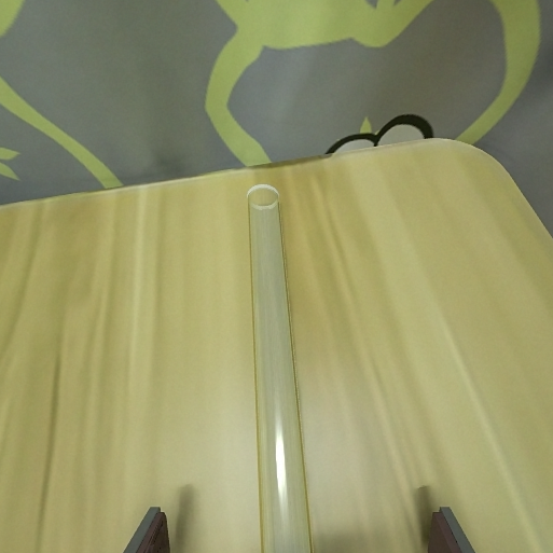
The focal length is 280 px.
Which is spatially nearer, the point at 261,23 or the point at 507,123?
the point at 261,23

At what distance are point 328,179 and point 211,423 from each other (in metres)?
0.17

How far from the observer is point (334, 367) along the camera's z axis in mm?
136

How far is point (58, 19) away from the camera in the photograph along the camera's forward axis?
0.14m

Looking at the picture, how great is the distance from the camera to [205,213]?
0.19 metres

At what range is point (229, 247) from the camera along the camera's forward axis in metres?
0.18

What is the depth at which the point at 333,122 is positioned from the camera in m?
0.18

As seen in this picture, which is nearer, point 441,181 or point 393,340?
point 393,340

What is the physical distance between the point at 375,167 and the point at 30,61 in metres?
0.19

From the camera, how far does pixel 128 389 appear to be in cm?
14.3

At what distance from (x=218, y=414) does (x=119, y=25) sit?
18.3 cm

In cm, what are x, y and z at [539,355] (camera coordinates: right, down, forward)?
(13.5, 4.1, 12.7)

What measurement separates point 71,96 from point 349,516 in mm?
244

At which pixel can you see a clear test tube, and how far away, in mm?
[280,464], 103 mm

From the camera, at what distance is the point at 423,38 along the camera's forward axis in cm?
13.8

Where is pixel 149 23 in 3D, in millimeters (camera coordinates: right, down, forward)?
(-56, -115, 144)

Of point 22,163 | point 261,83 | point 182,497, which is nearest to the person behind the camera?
point 182,497

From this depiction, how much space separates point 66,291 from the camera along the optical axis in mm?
173
